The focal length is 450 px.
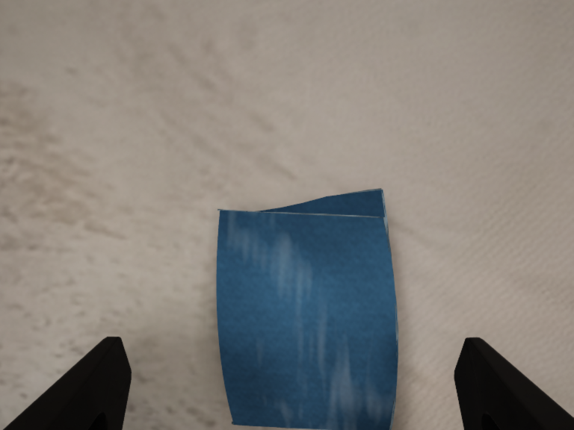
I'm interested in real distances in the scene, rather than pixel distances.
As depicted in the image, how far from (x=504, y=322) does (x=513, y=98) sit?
0.235ft

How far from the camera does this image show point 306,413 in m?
0.143

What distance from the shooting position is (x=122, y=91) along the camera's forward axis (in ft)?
0.441

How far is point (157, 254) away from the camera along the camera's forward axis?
0.143 metres

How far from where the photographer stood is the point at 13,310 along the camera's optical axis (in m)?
0.145

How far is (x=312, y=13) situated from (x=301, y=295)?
0.083 meters

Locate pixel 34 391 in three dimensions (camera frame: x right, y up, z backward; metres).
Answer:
(-0.084, -0.059, -0.150)

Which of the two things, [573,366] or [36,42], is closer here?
[36,42]

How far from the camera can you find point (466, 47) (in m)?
0.134

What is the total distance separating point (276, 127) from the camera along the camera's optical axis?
137 millimetres

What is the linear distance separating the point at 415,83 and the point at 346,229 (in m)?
0.048

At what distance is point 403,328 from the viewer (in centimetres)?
14.9

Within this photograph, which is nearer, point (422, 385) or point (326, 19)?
point (326, 19)

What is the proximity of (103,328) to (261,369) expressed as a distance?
53 millimetres

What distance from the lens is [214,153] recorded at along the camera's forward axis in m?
0.138

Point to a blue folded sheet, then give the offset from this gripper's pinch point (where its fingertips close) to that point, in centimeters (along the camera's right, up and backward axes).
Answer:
(303,351), offset (0.4, -1.0, -3.4)

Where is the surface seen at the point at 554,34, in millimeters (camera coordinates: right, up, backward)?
(79, 53, -133)
